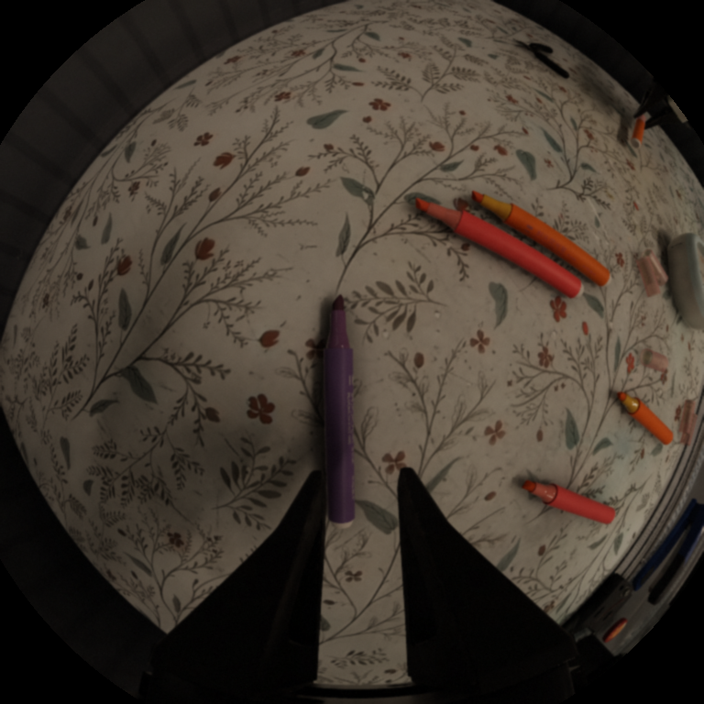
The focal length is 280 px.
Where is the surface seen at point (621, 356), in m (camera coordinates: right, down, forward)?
(0.213, 0.003, 0.150)

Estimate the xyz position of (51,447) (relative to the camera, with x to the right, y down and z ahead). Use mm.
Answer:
(-284, 91, 144)

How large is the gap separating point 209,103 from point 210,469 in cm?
30.2

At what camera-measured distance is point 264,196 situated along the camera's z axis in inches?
6.09

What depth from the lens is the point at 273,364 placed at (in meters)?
0.15

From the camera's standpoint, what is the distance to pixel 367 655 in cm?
13.6

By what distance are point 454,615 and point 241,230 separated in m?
0.19

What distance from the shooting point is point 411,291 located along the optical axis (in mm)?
152

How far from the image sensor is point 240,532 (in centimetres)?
14.4

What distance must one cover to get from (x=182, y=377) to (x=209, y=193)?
0.12 metres

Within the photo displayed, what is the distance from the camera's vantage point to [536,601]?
0.454 feet

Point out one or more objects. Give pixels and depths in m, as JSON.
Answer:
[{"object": "purple pen", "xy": [342, 498], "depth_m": 0.130}, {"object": "pink pen cap", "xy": [644, 274], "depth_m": 0.144}, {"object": "orange pen", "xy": [600, 272], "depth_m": 0.137}, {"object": "red pen", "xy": [529, 258], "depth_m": 0.138}]

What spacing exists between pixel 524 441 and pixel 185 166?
309 mm

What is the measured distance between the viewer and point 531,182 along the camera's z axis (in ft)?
0.51

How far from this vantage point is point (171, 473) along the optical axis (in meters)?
0.14
